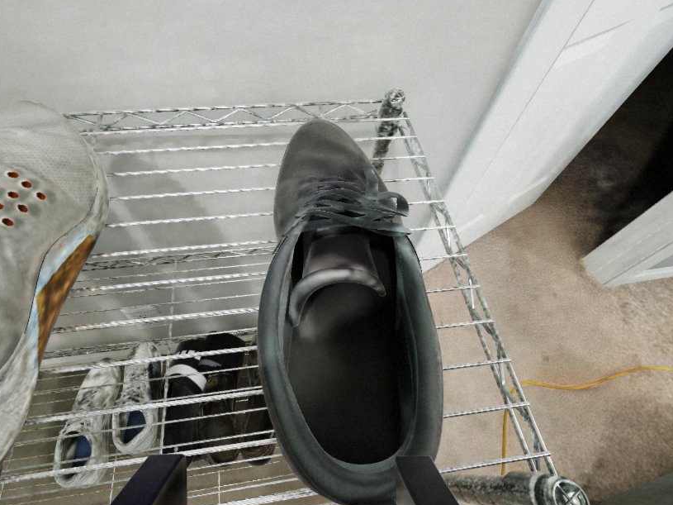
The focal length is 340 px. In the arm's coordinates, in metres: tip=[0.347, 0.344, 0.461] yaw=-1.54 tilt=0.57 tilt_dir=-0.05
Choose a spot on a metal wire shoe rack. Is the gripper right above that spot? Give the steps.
Metal wire shoe rack: pixel (505, 492)
Where the gripper would land: (291, 479)
Gap right in the picture ≈ 0.142 m
Gap up in the picture ≈ -0.005 m
Picture right, in the arm's axes = (cos(yaw), sin(yaw)) = (cos(-1.54), sin(-1.54)) = (0.031, -1.000)
Picture up, in the arm's axes = (-sin(yaw), cos(yaw)) = (1.000, 0.031)
Move = gap right × picture right + gap up × picture up = 0.142 × (0.031, -1.000) + (-0.005) × (1.000, 0.031) = (-0.001, -0.142) m
Goal = tip + move = (0.347, 0.344) + (-0.001, -0.142) = (0.346, 0.202) m
Length of the move = √((-0.001)² + (-0.142)²) = 0.142 m
Lined up (within 0.02 m)? 0.142 ≥ 0.02, so no
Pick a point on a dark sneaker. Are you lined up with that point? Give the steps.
Dark sneaker: pixel (345, 245)
Where the gripper would land: (291, 479)
Gap right in the picture ≈ 0.028 m
Gap up in the picture ≈ 0.118 m
Picture right, in the arm's axes = (cos(yaw), sin(yaw)) = (cos(-1.54), sin(-1.54)) = (0.031, -1.000)
Picture up, in the arm's axes = (-sin(yaw), cos(yaw)) = (1.000, 0.031)
Move = gap right × picture right + gap up × picture up = 0.028 × (0.031, -1.000) + 0.118 × (1.000, 0.031) = (0.119, -0.024) m
Goal = tip + move = (0.347, 0.344) + (0.119, -0.024) = (0.466, 0.320) m
Length of the move = √(0.119² + (-0.024)²) = 0.121 m
Lined up (within 0.02 m)? 0.121 ≥ 0.02, so no
